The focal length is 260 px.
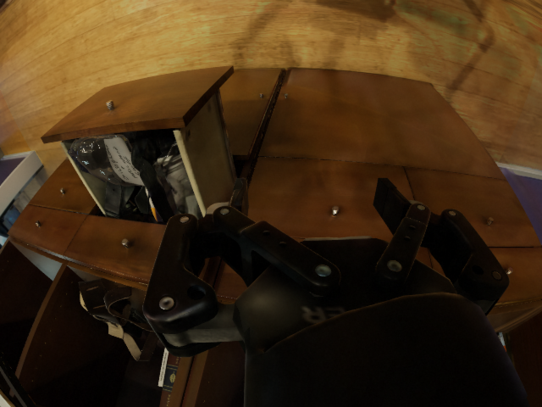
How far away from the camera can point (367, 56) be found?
0.976 metres

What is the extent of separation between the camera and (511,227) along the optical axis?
39.5 centimetres

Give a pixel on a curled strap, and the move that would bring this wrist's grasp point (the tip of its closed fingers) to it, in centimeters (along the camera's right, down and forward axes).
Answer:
(114, 315), offset (-31.8, 22.2, 20.8)

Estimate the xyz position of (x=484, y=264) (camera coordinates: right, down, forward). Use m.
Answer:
(0.090, 0.025, 0.079)

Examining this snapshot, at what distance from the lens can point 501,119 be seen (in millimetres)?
984

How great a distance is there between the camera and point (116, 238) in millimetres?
450

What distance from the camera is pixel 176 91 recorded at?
0.367 meters

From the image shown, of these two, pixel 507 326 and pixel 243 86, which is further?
pixel 243 86

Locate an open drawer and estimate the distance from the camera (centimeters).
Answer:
[202,103], 34.0 centimeters

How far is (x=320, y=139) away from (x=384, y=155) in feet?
0.552

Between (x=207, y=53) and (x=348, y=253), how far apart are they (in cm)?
128.5

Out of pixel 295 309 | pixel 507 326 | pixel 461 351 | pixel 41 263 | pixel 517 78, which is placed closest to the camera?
pixel 461 351

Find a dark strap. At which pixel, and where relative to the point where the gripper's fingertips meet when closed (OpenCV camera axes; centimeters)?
(137,157), offset (-26.6, -6.8, 23.6)

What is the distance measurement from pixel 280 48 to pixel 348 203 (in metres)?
0.899

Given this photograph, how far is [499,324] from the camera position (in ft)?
1.125

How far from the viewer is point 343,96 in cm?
83.7

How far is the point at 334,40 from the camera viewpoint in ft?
3.129

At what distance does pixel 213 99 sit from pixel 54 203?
55.8cm

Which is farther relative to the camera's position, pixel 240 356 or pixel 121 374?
pixel 121 374

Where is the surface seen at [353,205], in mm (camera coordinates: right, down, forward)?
(159, 4, 476)
